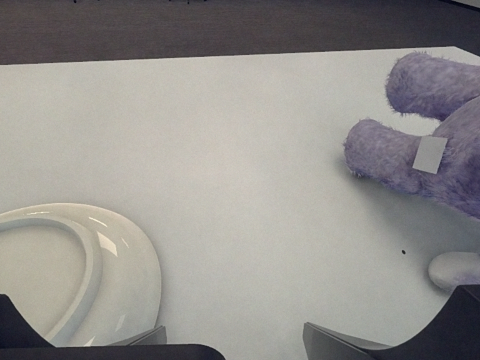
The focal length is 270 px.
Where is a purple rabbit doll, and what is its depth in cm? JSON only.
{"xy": [392, 162], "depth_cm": 23.5}
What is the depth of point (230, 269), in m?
0.214
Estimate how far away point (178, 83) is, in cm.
45.7
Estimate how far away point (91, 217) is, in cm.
21.2
